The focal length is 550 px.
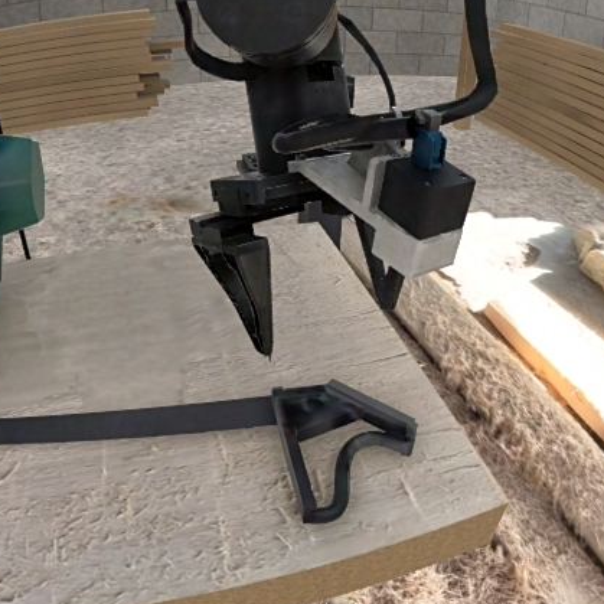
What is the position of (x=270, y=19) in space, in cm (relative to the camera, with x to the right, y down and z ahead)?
(-1.2, -11.1, 19.9)

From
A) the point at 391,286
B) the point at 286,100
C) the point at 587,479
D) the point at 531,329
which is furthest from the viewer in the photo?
the point at 531,329

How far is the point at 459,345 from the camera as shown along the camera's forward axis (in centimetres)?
141.0

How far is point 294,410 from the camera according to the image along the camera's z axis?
36.4 cm

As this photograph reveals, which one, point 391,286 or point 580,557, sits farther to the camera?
point 580,557

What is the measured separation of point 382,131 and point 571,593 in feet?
3.410

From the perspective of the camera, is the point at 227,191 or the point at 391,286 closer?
the point at 227,191

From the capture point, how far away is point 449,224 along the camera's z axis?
0.231 meters

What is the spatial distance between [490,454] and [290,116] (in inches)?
43.17

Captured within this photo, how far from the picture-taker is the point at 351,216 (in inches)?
78.87

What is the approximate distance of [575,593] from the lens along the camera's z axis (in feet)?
2.900

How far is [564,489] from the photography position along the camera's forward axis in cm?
103.5

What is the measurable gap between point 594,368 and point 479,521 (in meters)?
1.262

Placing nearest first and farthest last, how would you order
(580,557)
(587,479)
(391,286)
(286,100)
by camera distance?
(286,100)
(391,286)
(580,557)
(587,479)

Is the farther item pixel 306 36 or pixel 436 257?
pixel 436 257

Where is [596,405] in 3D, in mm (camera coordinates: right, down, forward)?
(744, 263, 1253)

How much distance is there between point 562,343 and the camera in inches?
57.34

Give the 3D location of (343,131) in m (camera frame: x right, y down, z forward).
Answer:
(0.018, -0.074, 0.233)

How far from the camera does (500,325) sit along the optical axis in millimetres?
1568

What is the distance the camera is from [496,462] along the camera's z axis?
116.2 cm

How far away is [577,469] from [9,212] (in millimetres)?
1152

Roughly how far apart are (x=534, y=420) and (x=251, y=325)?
107.1cm

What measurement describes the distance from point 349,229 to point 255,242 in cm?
167.3
